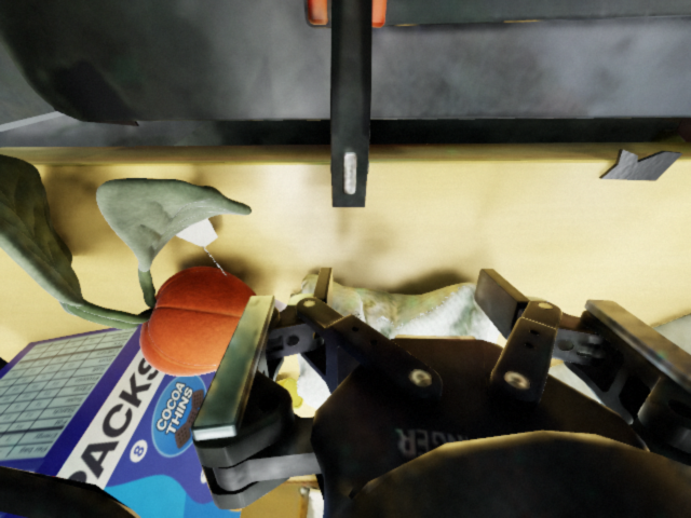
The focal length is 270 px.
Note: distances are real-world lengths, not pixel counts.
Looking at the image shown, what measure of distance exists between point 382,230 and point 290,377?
23.3 cm

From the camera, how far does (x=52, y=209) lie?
18.0 cm

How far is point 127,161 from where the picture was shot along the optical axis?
0.164 metres

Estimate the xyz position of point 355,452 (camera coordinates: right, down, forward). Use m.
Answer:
(0.002, 0.044, 0.061)

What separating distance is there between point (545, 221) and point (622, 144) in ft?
0.244

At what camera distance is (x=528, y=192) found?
172mm

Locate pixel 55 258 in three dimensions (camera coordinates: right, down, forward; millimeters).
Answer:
(-157, 0, 144)

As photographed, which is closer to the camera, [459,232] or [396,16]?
[396,16]

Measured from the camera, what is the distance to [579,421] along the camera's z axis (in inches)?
2.66

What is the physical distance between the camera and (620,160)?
0.505ft

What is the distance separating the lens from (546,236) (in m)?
0.194

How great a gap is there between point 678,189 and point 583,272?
0.245 ft

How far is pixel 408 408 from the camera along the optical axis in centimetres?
7.1

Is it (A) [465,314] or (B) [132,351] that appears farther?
(B) [132,351]

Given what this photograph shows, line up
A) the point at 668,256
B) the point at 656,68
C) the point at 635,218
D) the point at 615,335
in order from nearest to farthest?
1. the point at 615,335
2. the point at 656,68
3. the point at 635,218
4. the point at 668,256

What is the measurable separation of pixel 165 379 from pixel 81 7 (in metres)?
0.268

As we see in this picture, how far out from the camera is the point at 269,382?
0.251 feet
